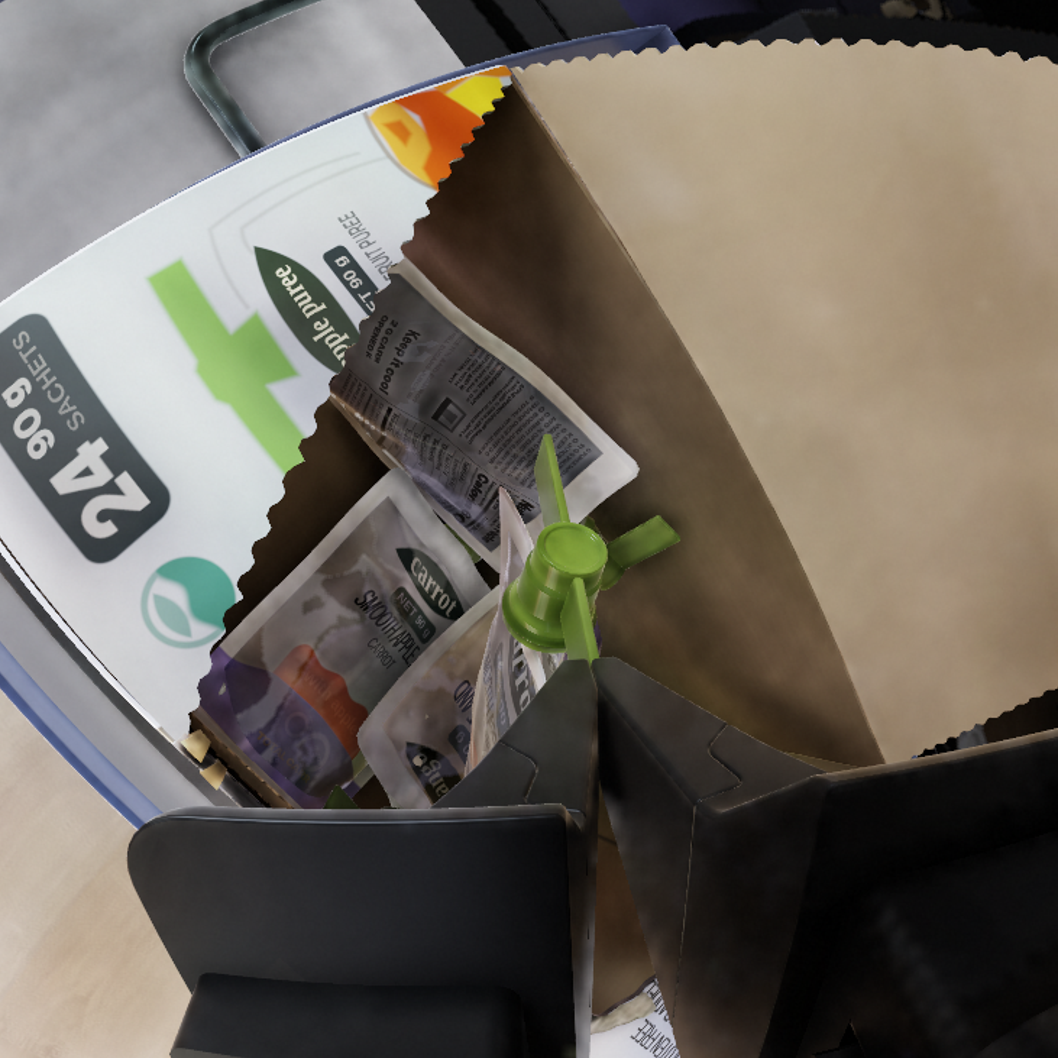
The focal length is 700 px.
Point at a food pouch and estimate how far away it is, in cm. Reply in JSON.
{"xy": [546, 592], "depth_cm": 12.2}
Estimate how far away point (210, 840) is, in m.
0.04
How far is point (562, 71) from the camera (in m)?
0.13
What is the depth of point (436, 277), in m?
0.20
